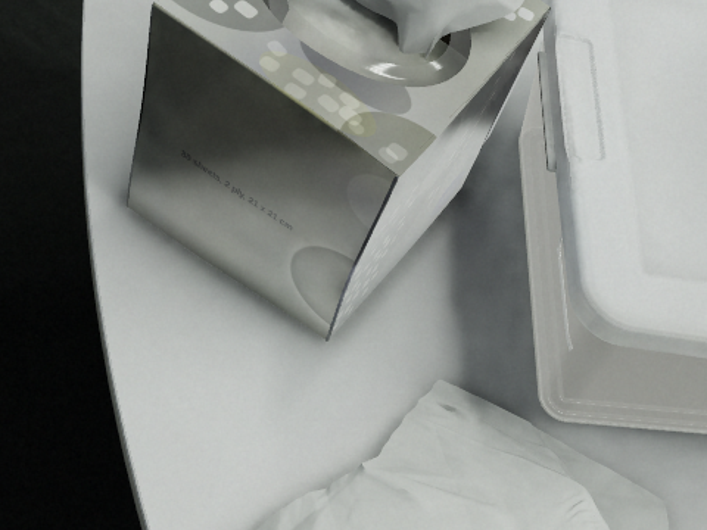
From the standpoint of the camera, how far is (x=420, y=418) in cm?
50.8

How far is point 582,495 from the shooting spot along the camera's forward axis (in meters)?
0.476

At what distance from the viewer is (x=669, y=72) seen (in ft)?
1.633

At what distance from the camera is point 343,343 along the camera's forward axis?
0.535 m

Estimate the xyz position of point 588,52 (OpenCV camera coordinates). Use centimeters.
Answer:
(9.5, -8.6, 48.9)

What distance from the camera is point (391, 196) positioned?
1.443ft

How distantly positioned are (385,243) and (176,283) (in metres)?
0.095

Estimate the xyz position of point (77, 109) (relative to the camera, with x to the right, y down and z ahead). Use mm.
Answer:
(-320, -180, 1446)

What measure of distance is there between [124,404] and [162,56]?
0.141m

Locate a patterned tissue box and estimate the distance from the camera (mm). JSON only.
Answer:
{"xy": [351, 122], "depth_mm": 433}

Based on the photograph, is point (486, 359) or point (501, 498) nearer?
point (501, 498)

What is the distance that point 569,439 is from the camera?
20.97 inches

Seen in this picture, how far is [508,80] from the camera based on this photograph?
0.507 metres

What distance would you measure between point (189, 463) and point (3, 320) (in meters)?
0.853

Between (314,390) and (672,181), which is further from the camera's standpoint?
(314,390)

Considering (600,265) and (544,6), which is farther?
(544,6)

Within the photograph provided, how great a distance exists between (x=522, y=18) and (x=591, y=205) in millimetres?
84

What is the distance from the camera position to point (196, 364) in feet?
1.694
